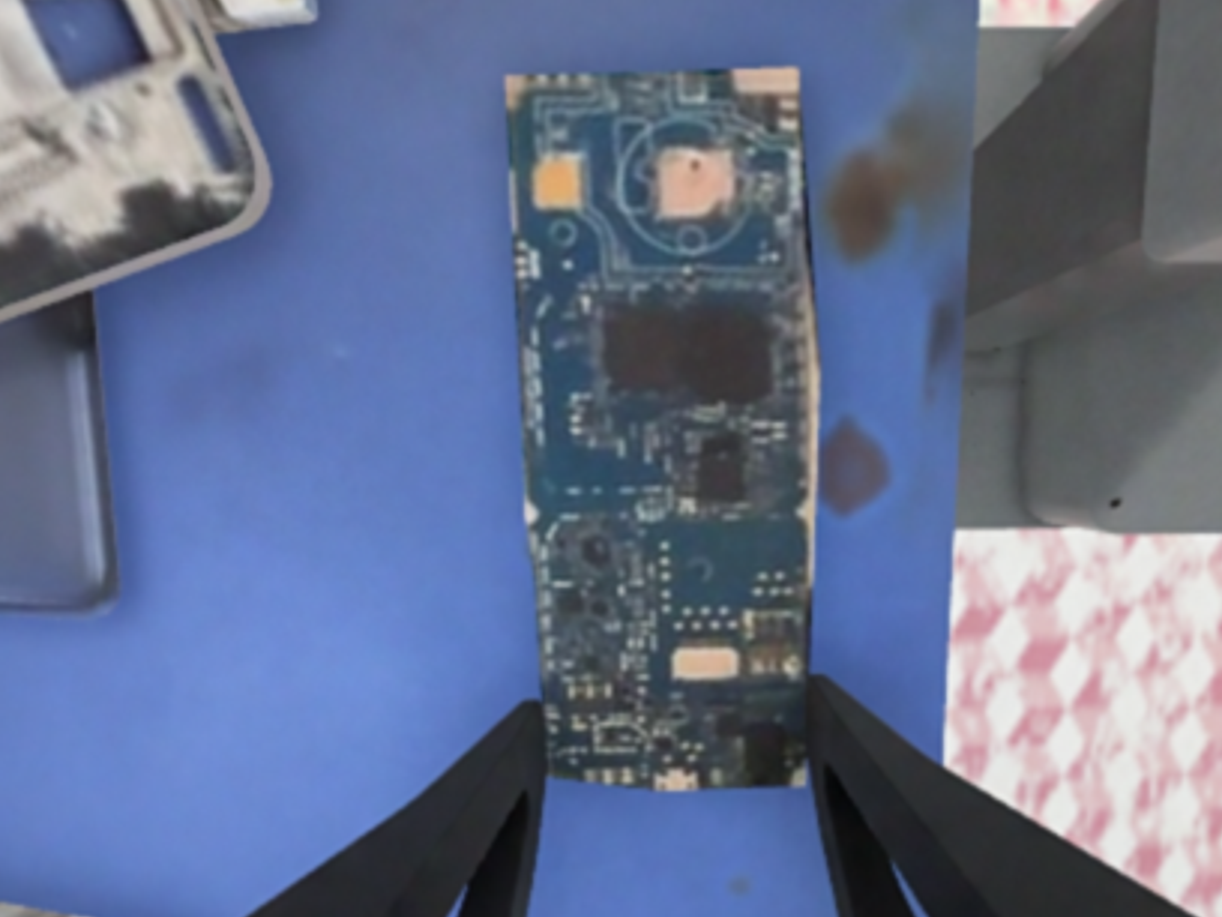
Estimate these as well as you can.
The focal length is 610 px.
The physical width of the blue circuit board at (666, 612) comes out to 50 millimeters.
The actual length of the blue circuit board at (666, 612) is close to 121 millimeters.
